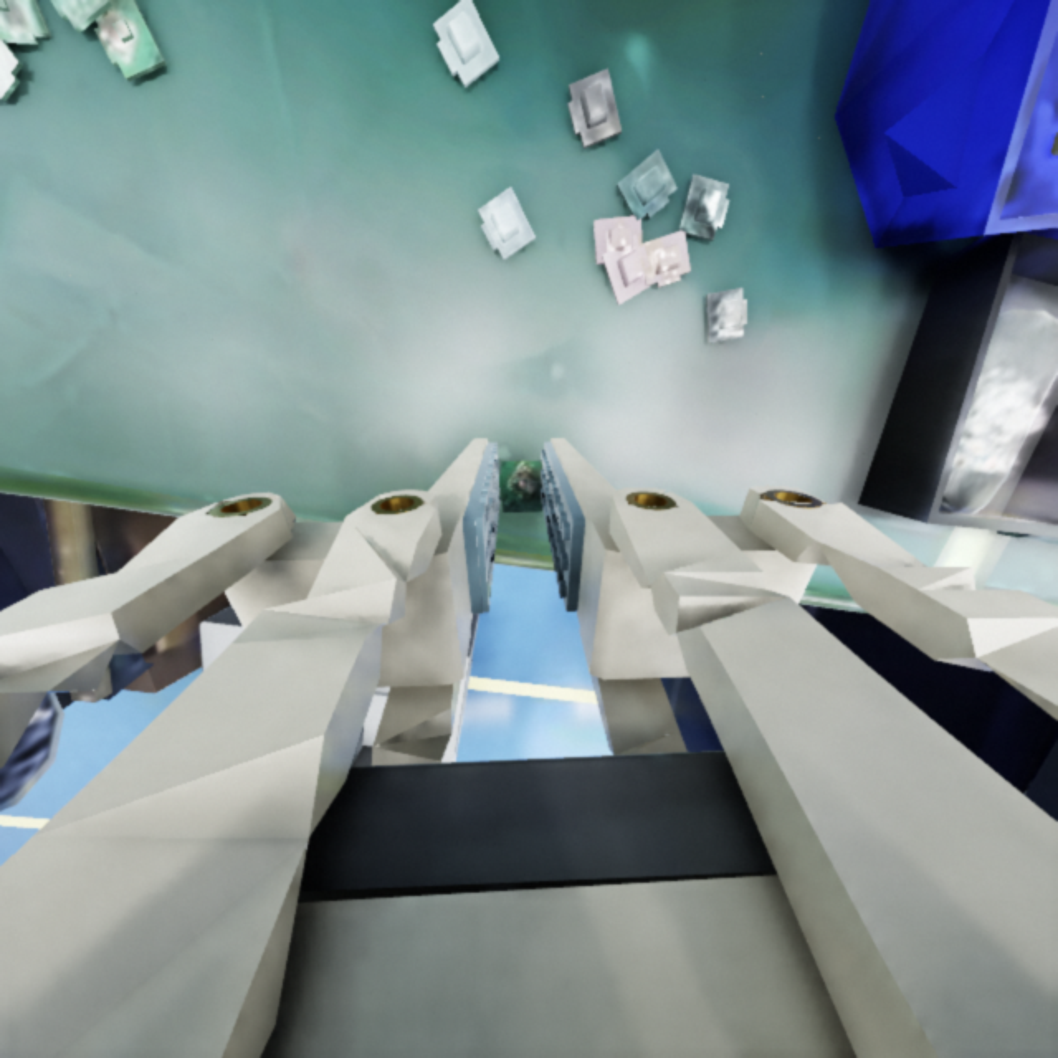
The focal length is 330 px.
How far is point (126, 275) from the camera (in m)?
0.112
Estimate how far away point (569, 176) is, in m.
0.110
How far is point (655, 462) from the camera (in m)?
0.135
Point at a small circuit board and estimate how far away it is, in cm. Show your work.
Position in the image: (113, 25)
Edges: (104, 48), (148, 27)
Span in pixels = √((148 − 104)² + (48 − 27)²) = 49 px
Actual span ≈ 1.5 cm
Distance = focal length × actual span / span in pixels = 330 × 1.5 / 49 = 10.1 cm
